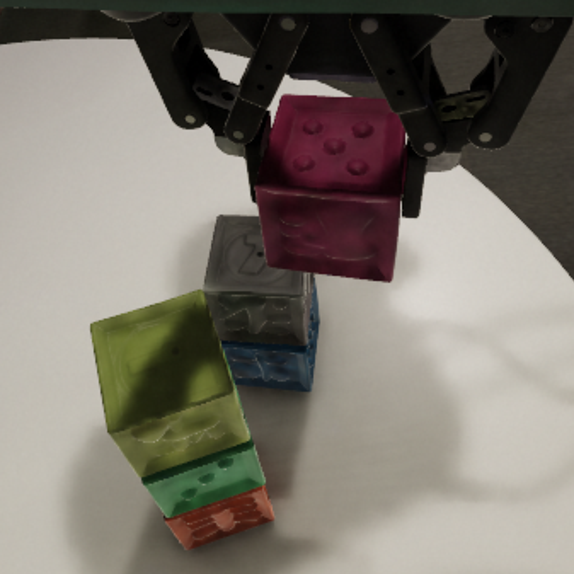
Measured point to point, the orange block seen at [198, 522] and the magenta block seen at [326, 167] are 21.8cm apart.
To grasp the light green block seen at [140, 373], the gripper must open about 5.3cm.
